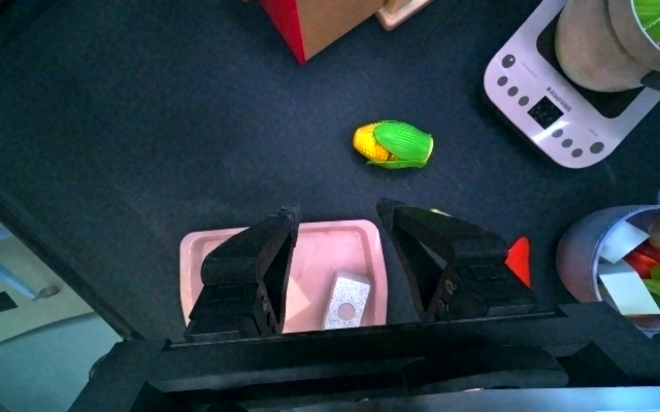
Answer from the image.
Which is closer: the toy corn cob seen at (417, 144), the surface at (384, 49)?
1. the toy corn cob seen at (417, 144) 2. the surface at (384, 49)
1.
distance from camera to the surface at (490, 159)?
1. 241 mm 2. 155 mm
1.
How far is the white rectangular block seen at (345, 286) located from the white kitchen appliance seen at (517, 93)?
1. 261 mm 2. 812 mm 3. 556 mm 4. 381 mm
1.
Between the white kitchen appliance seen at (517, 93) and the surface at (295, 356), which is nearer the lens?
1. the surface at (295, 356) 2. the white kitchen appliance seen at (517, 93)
1.
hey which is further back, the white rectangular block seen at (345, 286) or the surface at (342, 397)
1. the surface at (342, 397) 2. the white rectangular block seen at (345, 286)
2.
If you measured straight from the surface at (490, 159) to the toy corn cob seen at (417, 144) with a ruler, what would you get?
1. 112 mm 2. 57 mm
1.
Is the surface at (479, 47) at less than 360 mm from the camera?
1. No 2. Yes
2.
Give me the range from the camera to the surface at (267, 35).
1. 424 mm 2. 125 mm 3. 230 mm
3.
